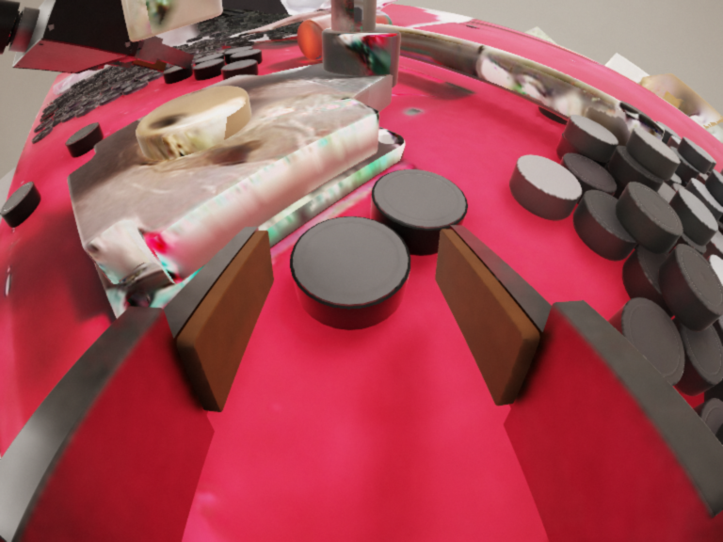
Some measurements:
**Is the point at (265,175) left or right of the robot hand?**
Left for the point at (265,175).

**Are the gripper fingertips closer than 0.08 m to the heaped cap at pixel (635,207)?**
Nope.

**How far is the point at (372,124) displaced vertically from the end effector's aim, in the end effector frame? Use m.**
Roughly 0.034 m up.

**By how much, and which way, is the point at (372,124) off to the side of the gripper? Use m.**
Something like 0.008 m to the right.

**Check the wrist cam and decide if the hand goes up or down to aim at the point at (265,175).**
Up.

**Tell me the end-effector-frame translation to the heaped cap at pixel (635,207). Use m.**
Move 0.116 m to the right, 0.015 m up and 0.016 m forward.

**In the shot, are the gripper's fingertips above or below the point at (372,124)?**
The gripper's fingertips appear below the point at (372,124) in the shot.

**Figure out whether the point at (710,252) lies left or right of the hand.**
Easy: right.

